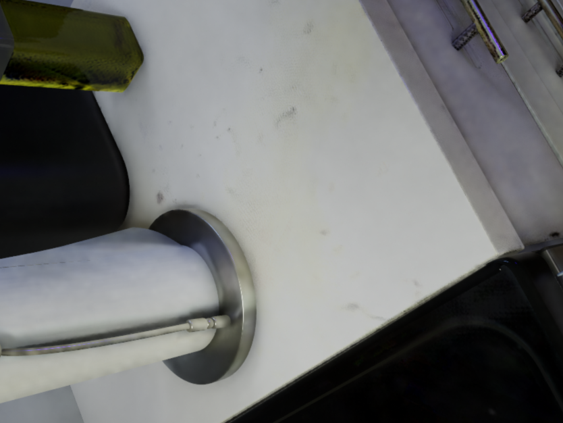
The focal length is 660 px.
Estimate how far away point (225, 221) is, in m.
0.60
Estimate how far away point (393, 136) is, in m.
0.46
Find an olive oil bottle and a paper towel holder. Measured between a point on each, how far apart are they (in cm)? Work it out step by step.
Olive oil bottle: at (41, 55), depth ~ 57.4 cm
Paper towel holder: at (240, 297), depth ~ 57.4 cm
Difference across the image ~ 27.4 cm
Depth difference = 57.4 - 57.4 = 0.0 cm
Straight-line distance = sqrt(difference across the image**2 + depth difference**2) = sqrt(27.4**2 + 0.0**2) = 27.4 cm
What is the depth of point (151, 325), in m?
0.55
